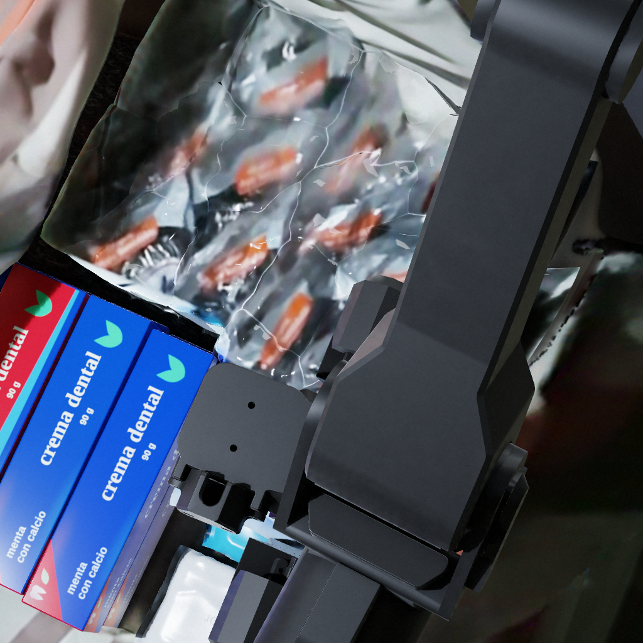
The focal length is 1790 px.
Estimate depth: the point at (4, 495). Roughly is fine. about 89 centimetres
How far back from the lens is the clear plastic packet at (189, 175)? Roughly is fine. about 92 centimetres
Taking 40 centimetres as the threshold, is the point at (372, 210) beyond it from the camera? yep
